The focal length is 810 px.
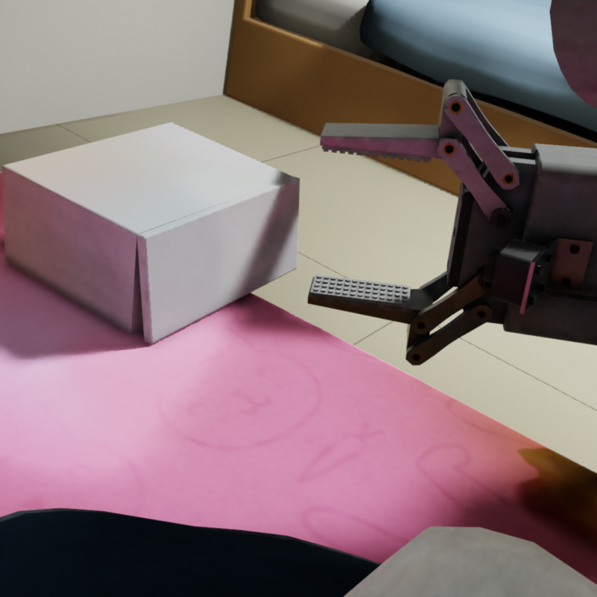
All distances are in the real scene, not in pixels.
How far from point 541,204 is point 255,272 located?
0.467 feet

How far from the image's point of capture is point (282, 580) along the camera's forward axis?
200 millimetres

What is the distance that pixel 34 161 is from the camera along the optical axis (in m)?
0.374

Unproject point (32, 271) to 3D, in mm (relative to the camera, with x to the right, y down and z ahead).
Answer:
(-125, -13, 384)

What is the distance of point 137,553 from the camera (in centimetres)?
19.5

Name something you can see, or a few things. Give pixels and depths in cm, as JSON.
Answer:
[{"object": "white box", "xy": [147, 235], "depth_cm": 33.2}]

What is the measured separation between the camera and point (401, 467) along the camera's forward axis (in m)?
0.314

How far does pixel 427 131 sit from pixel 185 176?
120 millimetres

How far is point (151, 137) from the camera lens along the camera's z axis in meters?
0.425

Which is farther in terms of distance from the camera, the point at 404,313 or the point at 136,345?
the point at 404,313

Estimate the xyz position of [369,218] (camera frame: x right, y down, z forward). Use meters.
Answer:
(0.203, -0.228, 2.336)

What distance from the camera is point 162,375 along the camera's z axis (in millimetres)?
338

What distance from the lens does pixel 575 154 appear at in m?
0.399

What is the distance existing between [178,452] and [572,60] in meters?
0.188

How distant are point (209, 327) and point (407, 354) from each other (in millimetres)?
124

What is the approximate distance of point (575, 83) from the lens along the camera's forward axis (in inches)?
9.60

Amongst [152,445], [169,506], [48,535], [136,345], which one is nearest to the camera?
[48,535]

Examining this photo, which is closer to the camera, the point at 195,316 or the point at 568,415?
the point at 195,316
